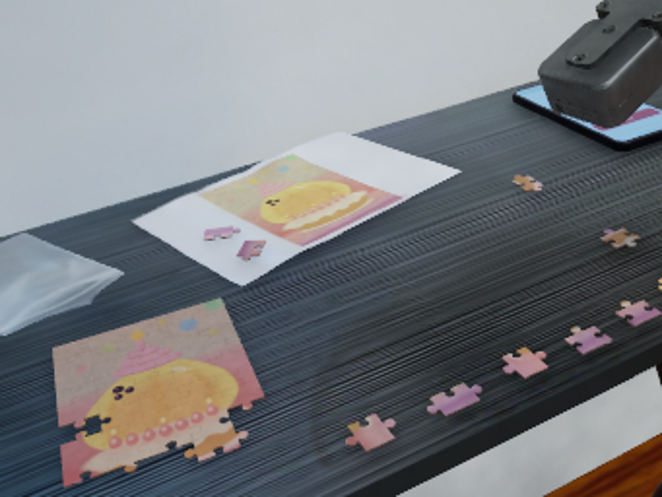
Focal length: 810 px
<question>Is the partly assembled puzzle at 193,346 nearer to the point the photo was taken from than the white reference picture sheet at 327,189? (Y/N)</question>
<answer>Y.</answer>
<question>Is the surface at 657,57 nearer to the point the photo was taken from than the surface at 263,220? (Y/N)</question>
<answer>Y.</answer>
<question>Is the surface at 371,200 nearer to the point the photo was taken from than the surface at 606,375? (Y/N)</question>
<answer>N.</answer>
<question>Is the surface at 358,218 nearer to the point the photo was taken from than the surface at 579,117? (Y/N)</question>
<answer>N.</answer>
